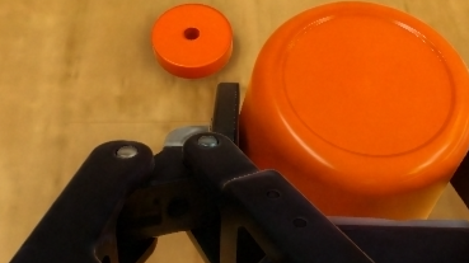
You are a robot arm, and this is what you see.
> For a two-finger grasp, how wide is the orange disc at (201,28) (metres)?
Somewhere near 0.036 metres.
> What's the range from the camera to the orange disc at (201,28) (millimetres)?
Close to 224 millimetres.
